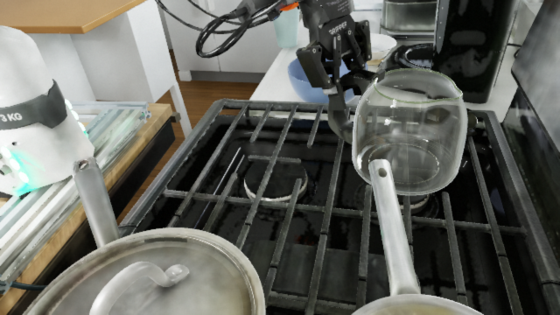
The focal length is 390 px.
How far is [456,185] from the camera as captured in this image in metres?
0.64

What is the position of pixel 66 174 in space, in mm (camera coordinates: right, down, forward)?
(-366, 29, 660)

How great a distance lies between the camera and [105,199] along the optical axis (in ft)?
1.37

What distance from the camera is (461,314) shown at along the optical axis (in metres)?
0.30

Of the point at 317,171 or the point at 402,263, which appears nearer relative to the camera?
the point at 402,263

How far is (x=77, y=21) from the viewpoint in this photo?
1.53 meters

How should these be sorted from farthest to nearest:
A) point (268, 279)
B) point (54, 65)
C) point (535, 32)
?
point (54, 65)
point (535, 32)
point (268, 279)

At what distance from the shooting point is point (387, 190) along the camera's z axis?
38.9 centimetres

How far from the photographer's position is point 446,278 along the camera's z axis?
0.49m

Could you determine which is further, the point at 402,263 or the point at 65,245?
the point at 65,245

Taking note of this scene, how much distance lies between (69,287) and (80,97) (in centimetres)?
185.3

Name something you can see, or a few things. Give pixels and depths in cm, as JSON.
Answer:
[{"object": "small open steel pot", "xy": [402, 262], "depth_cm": 33.8}, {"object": "glass coffee carafe", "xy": [387, 116], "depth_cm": 47.7}, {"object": "stovetop", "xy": [326, 310], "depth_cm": 40.3}]

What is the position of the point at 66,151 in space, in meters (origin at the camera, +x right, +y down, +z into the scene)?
(-0.364, -0.010, 0.656)

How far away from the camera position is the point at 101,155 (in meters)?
0.72

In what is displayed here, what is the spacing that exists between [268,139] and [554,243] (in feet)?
1.58

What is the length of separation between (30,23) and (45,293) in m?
1.62

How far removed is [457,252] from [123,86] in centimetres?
186.8

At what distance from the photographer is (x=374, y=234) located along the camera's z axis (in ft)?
1.85
